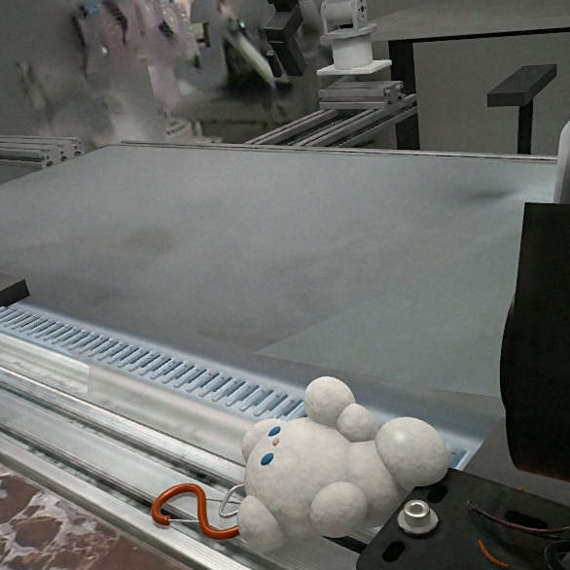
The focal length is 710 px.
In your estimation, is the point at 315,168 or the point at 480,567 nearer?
the point at 480,567

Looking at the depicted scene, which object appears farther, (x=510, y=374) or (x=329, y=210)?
(x=329, y=210)

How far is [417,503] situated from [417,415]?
107 millimetres

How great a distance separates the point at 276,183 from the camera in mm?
807

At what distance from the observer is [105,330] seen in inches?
20.83

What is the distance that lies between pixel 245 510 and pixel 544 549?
0.119 metres

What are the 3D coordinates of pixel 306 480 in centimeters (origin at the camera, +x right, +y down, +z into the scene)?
(0.9, 8.2, 29.7)

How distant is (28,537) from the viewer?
0.342 metres

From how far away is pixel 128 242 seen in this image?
700 millimetres

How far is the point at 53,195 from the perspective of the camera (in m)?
0.908

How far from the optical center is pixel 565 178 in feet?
0.513

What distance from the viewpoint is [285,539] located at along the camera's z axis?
0.995 ft

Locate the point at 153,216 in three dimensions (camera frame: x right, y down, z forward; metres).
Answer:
(-0.142, -0.074, 0.765)

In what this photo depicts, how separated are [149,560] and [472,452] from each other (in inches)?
6.28

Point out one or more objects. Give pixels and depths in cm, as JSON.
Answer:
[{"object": "red clip", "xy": [158, 502], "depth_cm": 34.4}, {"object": "white plush toy", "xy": [297, 494], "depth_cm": 29.6}]

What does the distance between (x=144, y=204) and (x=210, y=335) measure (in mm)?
354

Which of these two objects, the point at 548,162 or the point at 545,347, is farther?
the point at 548,162

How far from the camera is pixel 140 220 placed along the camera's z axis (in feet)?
2.492
